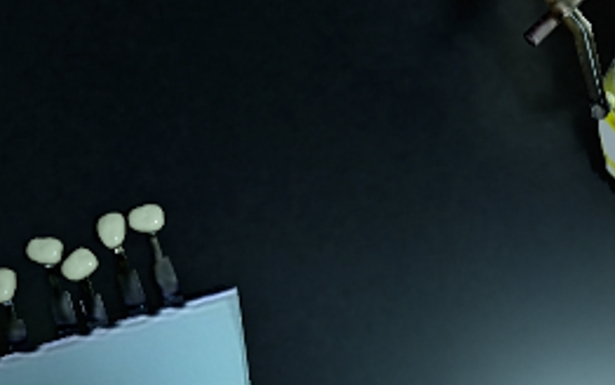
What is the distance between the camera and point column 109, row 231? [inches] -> Approximately 9.9 inches.
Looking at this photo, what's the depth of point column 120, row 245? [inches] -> Approximately 9.9 inches.
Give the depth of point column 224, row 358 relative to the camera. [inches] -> Approximately 9.2 inches.
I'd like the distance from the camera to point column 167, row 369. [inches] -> Approximately 9.2 inches.
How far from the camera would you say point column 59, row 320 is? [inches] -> Approximately 9.7 inches.
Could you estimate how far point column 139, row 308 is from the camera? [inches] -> Approximately 9.6 inches.
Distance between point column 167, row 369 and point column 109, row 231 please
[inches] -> Approximately 1.8 inches.
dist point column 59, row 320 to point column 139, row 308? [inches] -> Approximately 0.9 inches.
